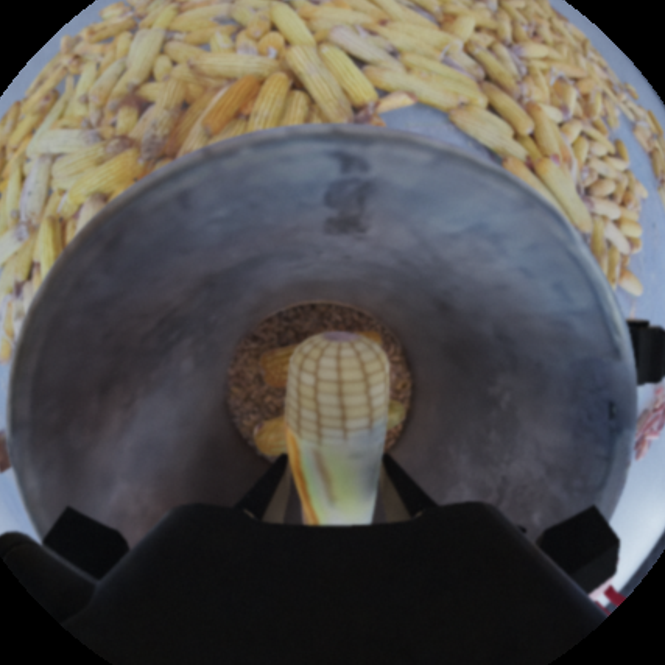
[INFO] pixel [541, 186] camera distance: 0.387 m
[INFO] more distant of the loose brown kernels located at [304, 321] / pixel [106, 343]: the loose brown kernels located at [304, 321]
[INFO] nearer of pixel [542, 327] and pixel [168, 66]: pixel [542, 327]
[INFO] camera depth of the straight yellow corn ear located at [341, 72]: 0.346 m
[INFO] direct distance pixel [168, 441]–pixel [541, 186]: 0.701 m
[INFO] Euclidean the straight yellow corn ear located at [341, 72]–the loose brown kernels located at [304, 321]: 0.462 m
